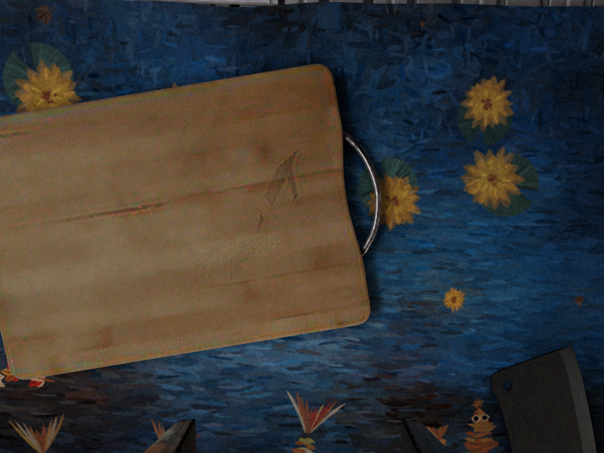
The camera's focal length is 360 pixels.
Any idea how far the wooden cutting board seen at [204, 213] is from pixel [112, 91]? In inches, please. roughly 5.5 in
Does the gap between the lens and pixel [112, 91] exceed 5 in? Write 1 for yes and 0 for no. 1
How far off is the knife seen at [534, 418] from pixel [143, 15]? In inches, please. roughly 20.6 in
